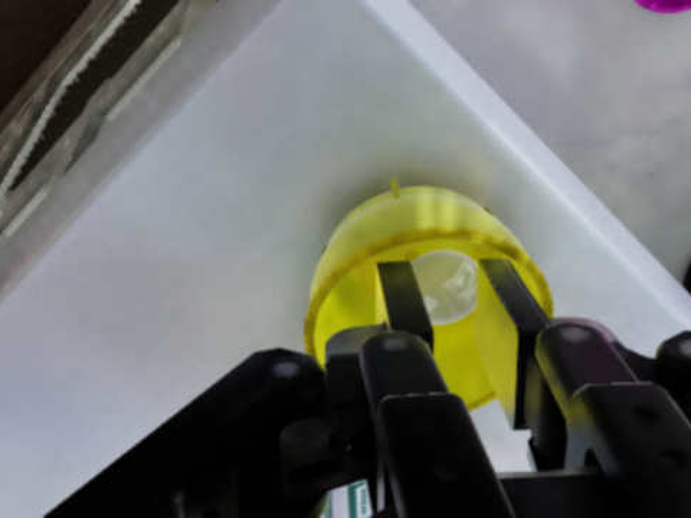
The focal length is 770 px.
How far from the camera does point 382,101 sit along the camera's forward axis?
183 mm

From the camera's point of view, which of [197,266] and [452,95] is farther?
[197,266]

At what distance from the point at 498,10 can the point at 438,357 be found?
0.24 meters

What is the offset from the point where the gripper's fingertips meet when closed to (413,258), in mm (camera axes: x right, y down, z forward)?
(-3, -10, 33)

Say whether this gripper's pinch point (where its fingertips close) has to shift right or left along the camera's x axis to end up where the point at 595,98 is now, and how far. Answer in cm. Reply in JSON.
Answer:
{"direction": "right", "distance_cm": 11.5}

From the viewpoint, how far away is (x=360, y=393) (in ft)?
0.41

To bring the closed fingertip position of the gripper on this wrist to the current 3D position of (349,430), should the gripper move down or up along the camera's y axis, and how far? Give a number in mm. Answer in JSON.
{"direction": "down", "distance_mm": 18}

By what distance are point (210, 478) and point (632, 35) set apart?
371 millimetres

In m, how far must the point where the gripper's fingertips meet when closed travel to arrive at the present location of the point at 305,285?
0.05

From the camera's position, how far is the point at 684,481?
0.09 m

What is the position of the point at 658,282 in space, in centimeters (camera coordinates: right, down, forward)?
(10.2, 0.8, 24.8)

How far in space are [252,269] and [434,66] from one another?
72 mm

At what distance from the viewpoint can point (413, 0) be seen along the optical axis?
381 mm

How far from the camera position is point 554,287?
0.721 ft

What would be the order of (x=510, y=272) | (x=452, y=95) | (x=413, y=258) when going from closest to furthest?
(x=510, y=272)
(x=452, y=95)
(x=413, y=258)

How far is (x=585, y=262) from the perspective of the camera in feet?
0.71

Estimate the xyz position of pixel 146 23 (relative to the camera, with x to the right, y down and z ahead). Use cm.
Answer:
(-18.2, -21.5, 70.7)

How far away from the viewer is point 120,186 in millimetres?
192

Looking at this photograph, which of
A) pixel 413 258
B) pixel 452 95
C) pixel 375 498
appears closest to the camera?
pixel 375 498

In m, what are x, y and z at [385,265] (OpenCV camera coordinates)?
(0.009, 0.001, 0.166)

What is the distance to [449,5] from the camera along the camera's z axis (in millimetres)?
384

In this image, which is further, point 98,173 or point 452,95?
point 98,173

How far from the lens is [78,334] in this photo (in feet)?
0.72

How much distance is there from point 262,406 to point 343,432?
0.02 meters

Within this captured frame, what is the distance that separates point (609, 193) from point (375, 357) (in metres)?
0.37

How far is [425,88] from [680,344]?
0.284ft
